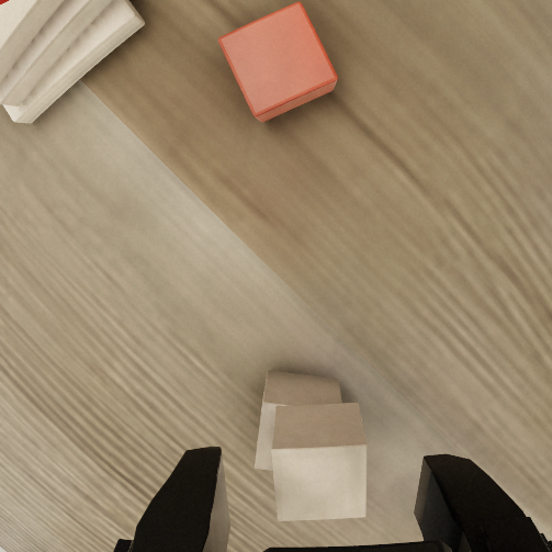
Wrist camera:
The pale cube located at (316, 482) closer than 9.9 centimeters to the lens?
nope

The red cube located at (263, 62) — depth? In cm, please. Tell me briefly.
Somewhere near 14.9 centimeters.

the depth at the spot at pixel (119, 136)? In cm, please. Answer in a sentence.
The depth is 18.4 centimeters.

What's the camera depth reading for the spot at pixel (179, 72)? In cm, please. Tell me briefly.
17.7 centimeters or so.

Could you check if the spot at pixel (168, 261) is closer to the camera than 10 centimeters?
nope

